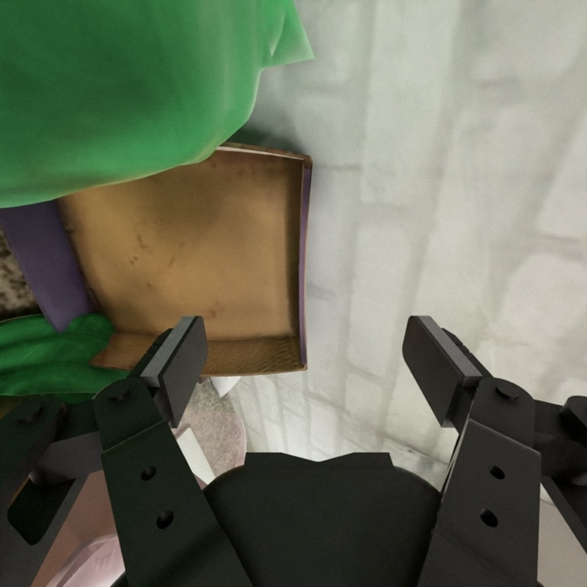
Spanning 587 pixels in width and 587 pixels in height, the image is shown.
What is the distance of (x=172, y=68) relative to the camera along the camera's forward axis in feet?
0.236

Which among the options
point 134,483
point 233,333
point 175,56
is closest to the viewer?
point 134,483

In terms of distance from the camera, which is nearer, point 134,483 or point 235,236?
point 134,483

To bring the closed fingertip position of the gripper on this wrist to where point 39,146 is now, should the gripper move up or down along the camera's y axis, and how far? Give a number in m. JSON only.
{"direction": "up", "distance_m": 0.051}

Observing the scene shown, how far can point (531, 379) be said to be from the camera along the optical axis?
221mm

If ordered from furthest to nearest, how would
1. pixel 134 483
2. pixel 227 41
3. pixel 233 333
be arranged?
1. pixel 233 333
2. pixel 227 41
3. pixel 134 483

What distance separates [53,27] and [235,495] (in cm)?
9.1

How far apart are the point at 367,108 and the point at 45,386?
0.347 m

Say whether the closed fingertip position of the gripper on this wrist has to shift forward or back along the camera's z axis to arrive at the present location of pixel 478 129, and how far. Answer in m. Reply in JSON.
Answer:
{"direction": "forward", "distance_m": 0.041}

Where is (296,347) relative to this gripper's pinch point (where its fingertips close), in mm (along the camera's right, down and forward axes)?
(-2, 44, 178)

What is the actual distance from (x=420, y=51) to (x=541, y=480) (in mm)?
210

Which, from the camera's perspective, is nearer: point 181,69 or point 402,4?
point 181,69

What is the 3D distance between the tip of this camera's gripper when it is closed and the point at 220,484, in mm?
75

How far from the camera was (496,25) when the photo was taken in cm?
13.9

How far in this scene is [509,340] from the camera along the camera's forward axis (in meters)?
0.214

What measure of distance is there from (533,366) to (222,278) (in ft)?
0.924

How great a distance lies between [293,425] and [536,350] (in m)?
0.397

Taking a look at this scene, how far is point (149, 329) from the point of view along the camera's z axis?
324 mm

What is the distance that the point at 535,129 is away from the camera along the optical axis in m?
0.150

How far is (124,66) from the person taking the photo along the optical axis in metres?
0.063

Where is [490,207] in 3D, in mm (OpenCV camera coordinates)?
(129, -56, 178)

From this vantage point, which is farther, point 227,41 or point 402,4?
point 402,4

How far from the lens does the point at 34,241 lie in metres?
0.239

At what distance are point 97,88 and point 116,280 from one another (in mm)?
273

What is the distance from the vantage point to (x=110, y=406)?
0.067 m

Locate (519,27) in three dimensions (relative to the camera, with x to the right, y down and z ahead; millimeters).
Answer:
(112, -132, 135)

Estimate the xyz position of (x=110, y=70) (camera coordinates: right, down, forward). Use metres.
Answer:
(-0.042, -0.051, 0.062)
